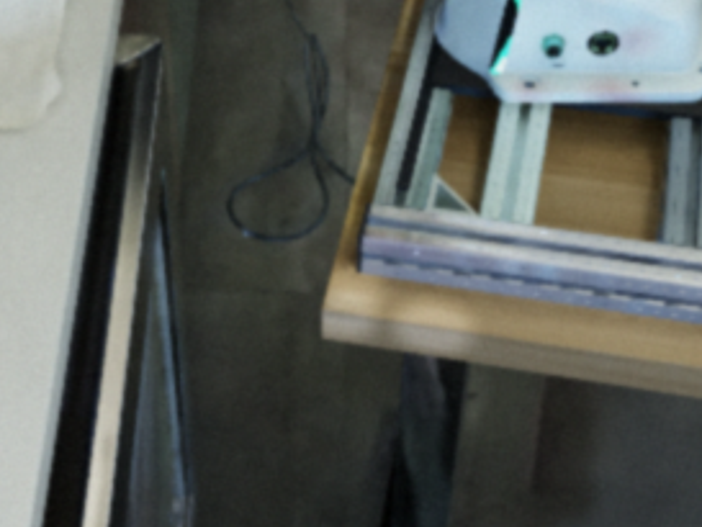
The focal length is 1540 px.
Q1. Give me the range from the camera to the spot at pixel (x=34, y=381).
A1. Estimated at 107 centimeters.

Q2. Give the depth of the spot at pixel (x=397, y=302) relative to the camera.
A2. Somewhere near 111 centimeters.

Q3. Next, the distance between the spot at pixel (x=376, y=196) and the spot at pixel (x=397, y=302).
A3. Looks like 8 centimeters.

Q4. Can you measure the spot at pixel (x=73, y=129) to the spot at pixel (x=523, y=196)?
A4. It comes to 38 centimeters.

Q5. Pick the nearer of the spot at pixel (x=397, y=500) and the spot at pixel (x=73, y=129).
A5. I'd say the spot at pixel (x=73, y=129).

Q6. For the log: distance between the spot at pixel (x=34, y=381) and the spot at pixel (x=397, y=500)?
A6. roughly 71 centimeters

